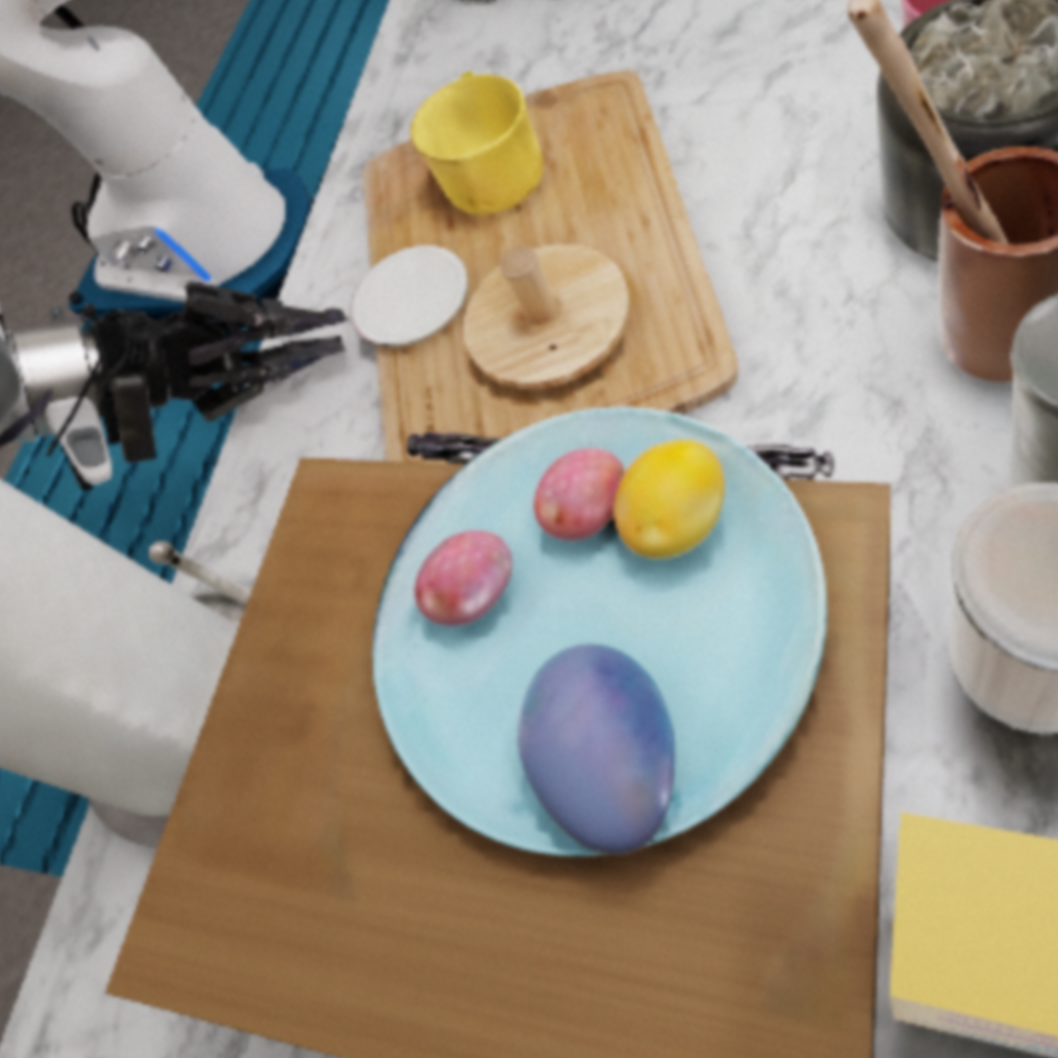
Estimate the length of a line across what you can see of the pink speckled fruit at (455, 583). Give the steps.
Physical size: about 6.3 cm
Endpoints: (423, 616), (502, 538)
Size in the image = sqrt((502 - 423)^2 + (616 - 538)^2) = 111 px
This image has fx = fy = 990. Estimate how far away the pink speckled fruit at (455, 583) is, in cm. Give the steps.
Distance = focal length * physical size / size in the image = 990 * 6.3 / 111 = 56.2 cm
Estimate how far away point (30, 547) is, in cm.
53.7
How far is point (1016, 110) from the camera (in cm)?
67.1
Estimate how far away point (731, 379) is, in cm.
77.5
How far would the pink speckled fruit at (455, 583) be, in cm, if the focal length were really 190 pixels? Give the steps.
Distance = focal length * physical size / size in the image = 190 * 6.3 / 111 = 10.8 cm
